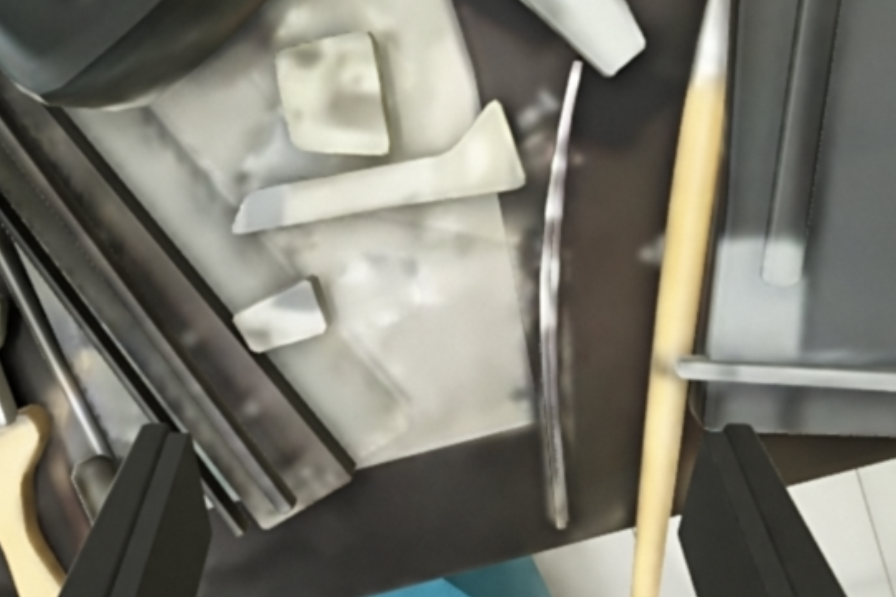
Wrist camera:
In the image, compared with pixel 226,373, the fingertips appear lower.
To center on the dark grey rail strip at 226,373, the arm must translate left.
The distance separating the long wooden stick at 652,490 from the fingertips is 9 inches.
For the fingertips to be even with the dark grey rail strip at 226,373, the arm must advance 6 inches.
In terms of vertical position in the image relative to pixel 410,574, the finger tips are further up.
